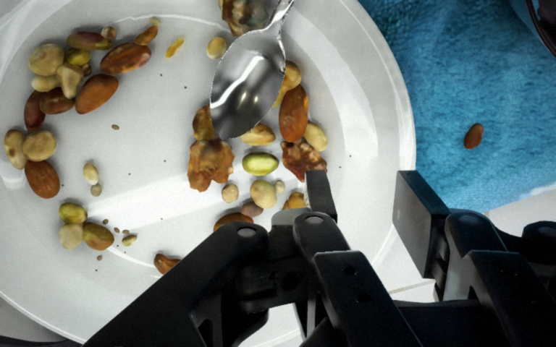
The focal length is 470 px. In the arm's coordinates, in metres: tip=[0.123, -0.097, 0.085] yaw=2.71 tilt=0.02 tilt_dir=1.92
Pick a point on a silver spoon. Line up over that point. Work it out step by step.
Silver spoon: at (253, 75)
Spot straight below the gripper: (342, 156)
Offset right in the image ≈ -0.039 m
Offset up in the image ≈ 0.035 m
Image right, in the arm's axes = (cos(yaw), sin(yaw)) = (cos(2.71), sin(2.71)) = (-0.908, 0.418)
Image up, in the arm's axes = (-sin(yaw), cos(yaw)) = (-0.418, -0.908)
Move = offset right × image right + offset up × image up = -0.039 × (-0.908, 0.418) + 0.035 × (-0.418, -0.908) = (0.021, -0.048) m
New position = tip + move = (0.123, -0.097) + (0.021, -0.048) = (0.144, -0.145) m
Distance to move = √(0.021² + (-0.048)²) = 0.052 m
Lined up before the move (within 0.02 m)? 0.052 ≥ 0.02, so no
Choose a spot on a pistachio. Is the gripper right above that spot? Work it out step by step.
Pistachio: at (68, 215)
Spot straight below the gripper: (342, 156)
Offset right in the image ≈ -0.127 m
Offset up in the image ≈ -0.031 m
Image right, in the arm's axes = (cos(yaw), sin(yaw)) = (cos(2.71), sin(2.71)) = (-0.908, 0.418)
Image up, in the arm's axes = (-sin(yaw), cos(yaw)) = (-0.418, -0.908)
Move = offset right × image right + offset up × image up = -0.127 × (-0.908, 0.418) + (-0.031) × (-0.418, -0.908) = (0.128, -0.025) m
New position = tip + move = (0.123, -0.097) + (0.128, -0.025) = (0.251, -0.122) m
Distance to move = √(0.128² + (-0.025)²) = 0.130 m
Lined up (within 0.02 m)? 0.130 ≥ 0.02, so no
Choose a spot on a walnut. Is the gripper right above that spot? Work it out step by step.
Walnut: at (203, 166)
Spot straight below the gripper: (342, 156)
Offset right in the image ≈ -0.062 m
Offset up in the image ≈ -0.004 m
Image right, in the arm's axes = (cos(yaw), sin(yaw)) = (cos(2.71), sin(2.71)) = (-0.908, 0.418)
Image up, in the arm's axes = (-sin(yaw), cos(yaw)) = (-0.418, -0.908)
Move = offset right × image right + offset up × image up = -0.062 × (-0.908, 0.418) + (-0.004) × (-0.418, -0.908) = (0.058, -0.022) m
New position = tip + move = (0.123, -0.097) + (0.058, -0.022) = (0.181, -0.119) m
Distance to move = √(0.058² + (-0.022)²) = 0.062 m
Lined up (within 0.02 m)? 0.062 ≥ 0.02, so no
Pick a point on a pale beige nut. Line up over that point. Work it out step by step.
Pale beige nut: at (49, 56)
Spot straight below the gripper: (342, 156)
Offset right in the image ≈ -0.122 m
Offset up in the image ≈ 0.042 m
Image right, in the arm's axes = (cos(yaw), sin(yaw)) = (cos(2.71), sin(2.71)) = (-0.908, 0.418)
Image up, in the arm's axes = (-sin(yaw), cos(yaw)) = (-0.418, -0.908)
Move = offset right × image right + offset up × image up = -0.122 × (-0.908, 0.418) + 0.042 × (-0.418, -0.908) = (0.093, -0.089) m
New position = tip + move = (0.123, -0.097) + (0.093, -0.089) = (0.216, -0.186) m
Distance to move = √(0.093² + (-0.089)²) = 0.129 m
Lined up before the move (within 0.02 m)? 0.129 ≥ 0.02, so no
